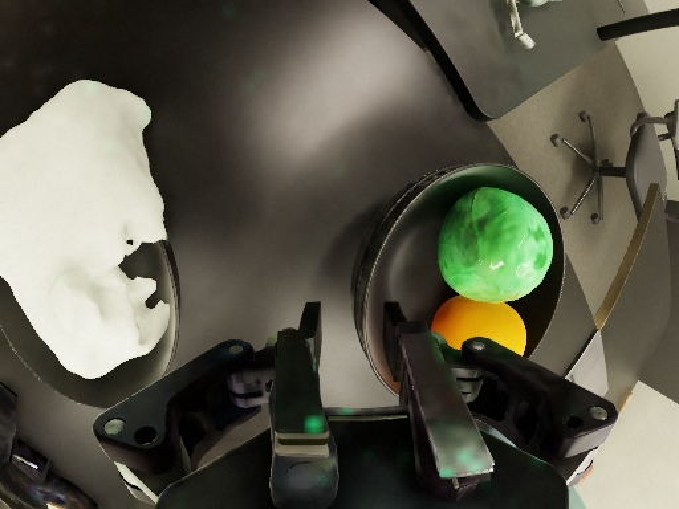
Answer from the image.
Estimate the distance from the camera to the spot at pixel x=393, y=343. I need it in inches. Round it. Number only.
4

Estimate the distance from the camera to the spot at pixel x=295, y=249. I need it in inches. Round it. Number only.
9

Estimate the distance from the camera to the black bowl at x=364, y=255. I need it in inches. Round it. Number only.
7

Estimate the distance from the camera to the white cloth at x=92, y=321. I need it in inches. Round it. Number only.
5

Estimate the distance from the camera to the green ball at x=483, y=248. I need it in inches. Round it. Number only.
6

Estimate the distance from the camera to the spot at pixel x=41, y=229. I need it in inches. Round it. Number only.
4

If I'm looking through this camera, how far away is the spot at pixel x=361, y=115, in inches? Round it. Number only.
8

